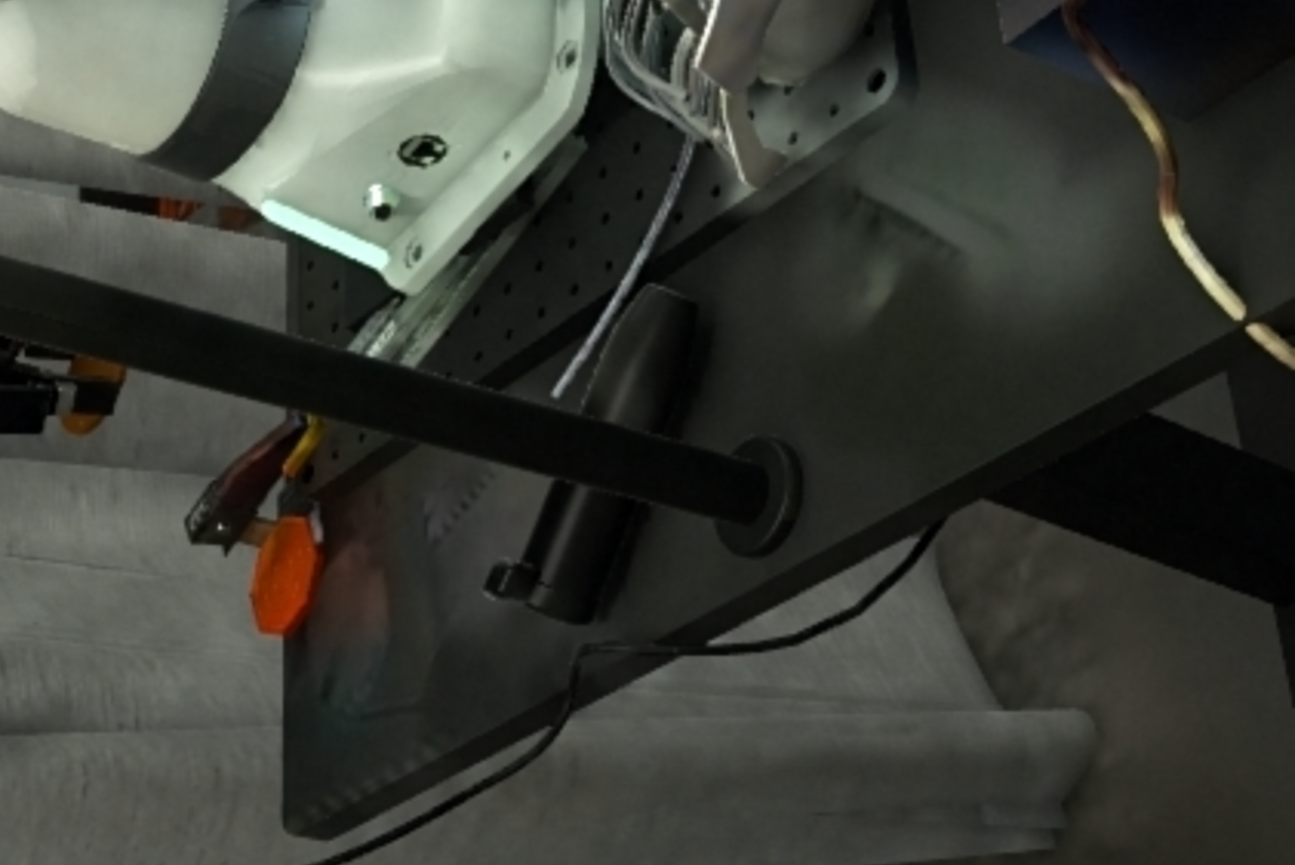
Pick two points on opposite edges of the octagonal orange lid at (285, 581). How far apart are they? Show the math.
Actual size ≈ 6.2 cm
Edge pixels: (275, 633), (298, 517)
Size in pixels = √((298 − 275)² + (633 − 517)²) = 118 px
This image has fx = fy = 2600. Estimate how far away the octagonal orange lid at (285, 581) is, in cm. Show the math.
Distance from the camera = focal length × actual size ÷ size in pixels = 2600 × 6.2 ÷ 118 = 136.6 cm
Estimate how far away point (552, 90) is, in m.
1.202
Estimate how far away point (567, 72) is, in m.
1.196
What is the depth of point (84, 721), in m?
1.603
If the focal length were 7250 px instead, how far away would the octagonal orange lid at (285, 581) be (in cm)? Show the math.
Distance from the camera = focal length × actual size ÷ size in pixels = 7250 × 6.2 ÷ 118 = 380.9 cm
